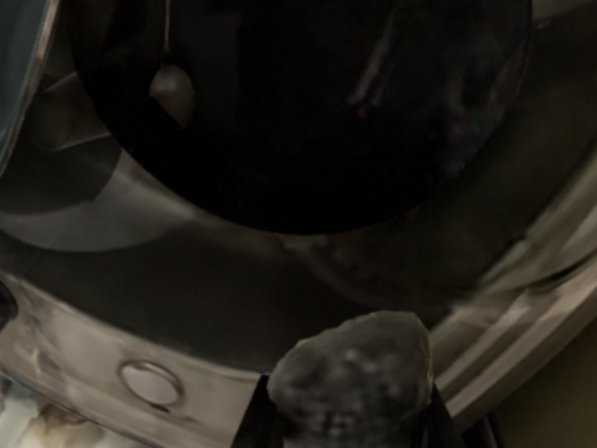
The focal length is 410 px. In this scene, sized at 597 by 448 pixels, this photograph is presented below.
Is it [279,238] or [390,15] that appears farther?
[279,238]

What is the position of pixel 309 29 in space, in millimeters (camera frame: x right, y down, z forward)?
(4, -107, 207)

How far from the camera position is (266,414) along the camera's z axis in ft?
0.32

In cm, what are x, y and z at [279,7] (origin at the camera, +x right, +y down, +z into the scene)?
(-1.2, -11.8, 20.2)

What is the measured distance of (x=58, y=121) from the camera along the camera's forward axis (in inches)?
7.85

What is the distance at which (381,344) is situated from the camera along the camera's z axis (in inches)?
3.40

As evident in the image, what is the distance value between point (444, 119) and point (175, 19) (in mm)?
169

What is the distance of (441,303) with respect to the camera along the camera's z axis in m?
0.18

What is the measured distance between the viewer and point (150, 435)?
0.731ft

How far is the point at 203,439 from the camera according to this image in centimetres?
22.6

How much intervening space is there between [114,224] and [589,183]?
10.61 inches

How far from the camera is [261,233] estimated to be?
29.5 cm

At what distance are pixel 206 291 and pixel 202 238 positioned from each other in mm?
48

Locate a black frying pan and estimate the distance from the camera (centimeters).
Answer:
[284, 3], 20.0 centimeters

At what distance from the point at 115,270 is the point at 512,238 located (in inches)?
8.43

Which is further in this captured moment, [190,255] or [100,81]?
[190,255]

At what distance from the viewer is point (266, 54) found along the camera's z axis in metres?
0.22

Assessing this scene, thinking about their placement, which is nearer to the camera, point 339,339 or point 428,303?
point 339,339
